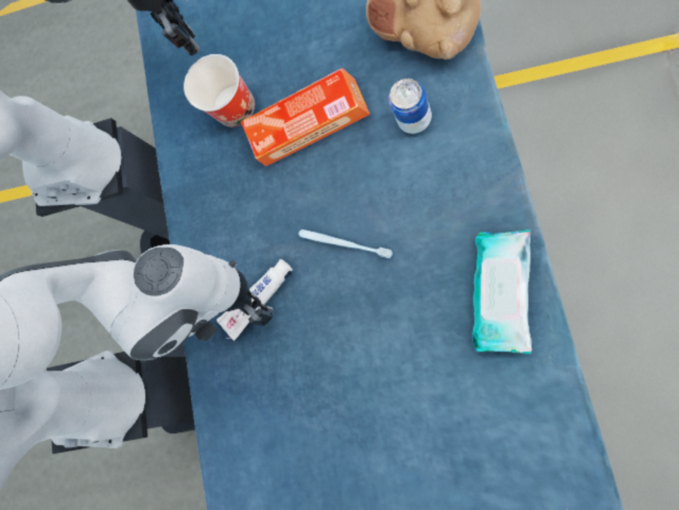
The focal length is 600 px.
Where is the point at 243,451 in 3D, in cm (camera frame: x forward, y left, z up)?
(110.4, 17.7, -36.1)

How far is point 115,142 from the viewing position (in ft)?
4.171

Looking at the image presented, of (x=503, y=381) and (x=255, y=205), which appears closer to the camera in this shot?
(x=503, y=381)

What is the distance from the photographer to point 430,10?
1039 millimetres

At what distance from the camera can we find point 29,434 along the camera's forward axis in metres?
0.893

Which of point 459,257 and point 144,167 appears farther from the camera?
point 144,167

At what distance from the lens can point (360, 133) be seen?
1154 millimetres

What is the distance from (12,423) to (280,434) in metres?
0.438

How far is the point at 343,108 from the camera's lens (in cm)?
111.5

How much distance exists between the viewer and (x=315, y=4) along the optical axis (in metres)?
1.227

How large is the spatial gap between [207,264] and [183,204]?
40.5 centimetres

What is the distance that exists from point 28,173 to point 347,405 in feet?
2.613

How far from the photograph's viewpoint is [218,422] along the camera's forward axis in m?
1.126

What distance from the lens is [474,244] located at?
1.063m

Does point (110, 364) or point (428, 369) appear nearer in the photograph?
point (428, 369)

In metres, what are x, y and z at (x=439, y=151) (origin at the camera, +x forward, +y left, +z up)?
(1.108, -0.186, 0.191)

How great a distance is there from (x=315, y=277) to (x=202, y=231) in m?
0.260
